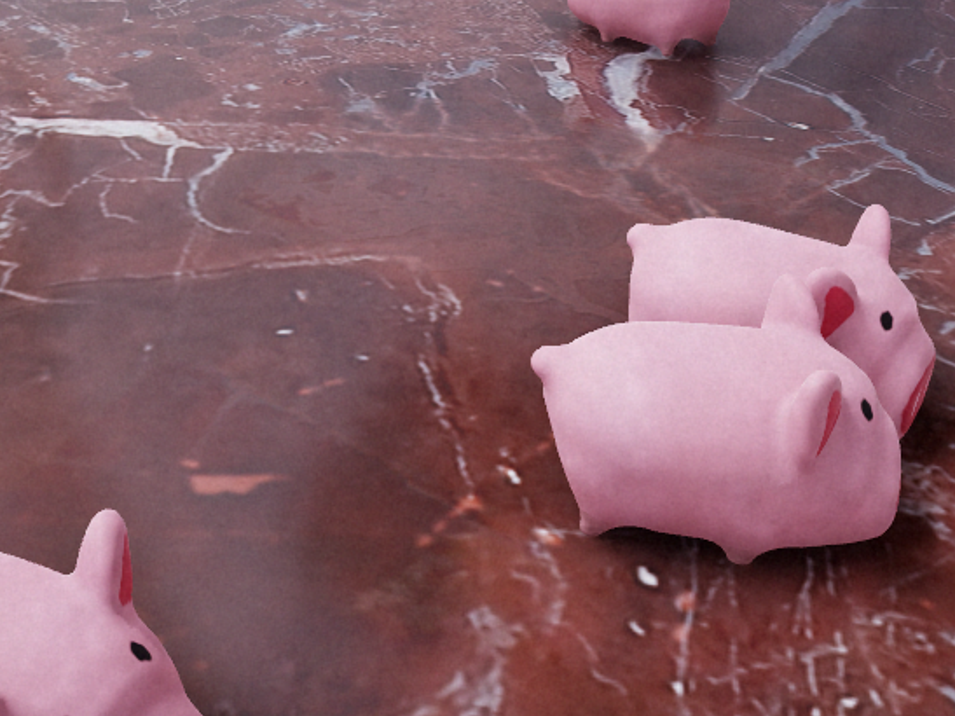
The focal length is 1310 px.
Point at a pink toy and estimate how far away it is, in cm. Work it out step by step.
Pixel: (676, 395)
Edge pixels: (569, 482), (876, 392)
Span in the image = sqrt((876 - 569)^2 + (482 - 392)^2) = 320 px
Physical span: about 4.0 cm
Distance = focal length * physical span / span in the image = 1310 * 4.0 / 320 = 16.4 cm
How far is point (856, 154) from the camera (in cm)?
29.6
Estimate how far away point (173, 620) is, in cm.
15.7
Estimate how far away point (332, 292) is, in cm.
23.0
